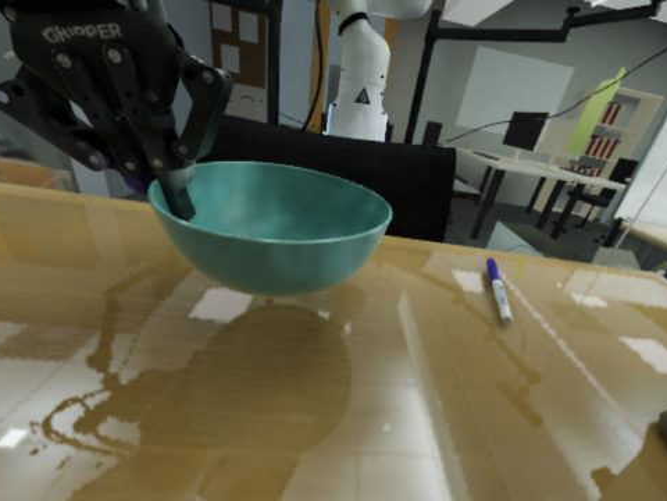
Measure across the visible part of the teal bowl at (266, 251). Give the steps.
Actual span ≈ 13.1 cm
Opposite edges: (154, 214), (377, 246)
Span in pixels = √((377 - 154)² + (246 - 214)²) = 225 px
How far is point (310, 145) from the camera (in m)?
0.49
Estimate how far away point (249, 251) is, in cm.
14.5
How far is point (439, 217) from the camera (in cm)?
53.4
